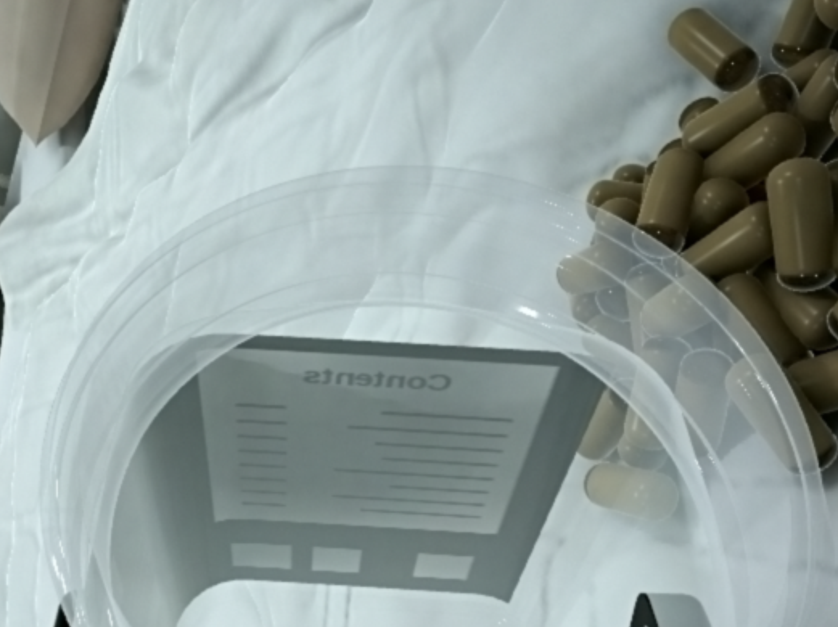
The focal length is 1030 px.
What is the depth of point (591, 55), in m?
0.294
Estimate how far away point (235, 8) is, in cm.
59.6
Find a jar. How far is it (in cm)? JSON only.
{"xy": [298, 560], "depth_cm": 18.0}
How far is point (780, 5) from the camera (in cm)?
25.2
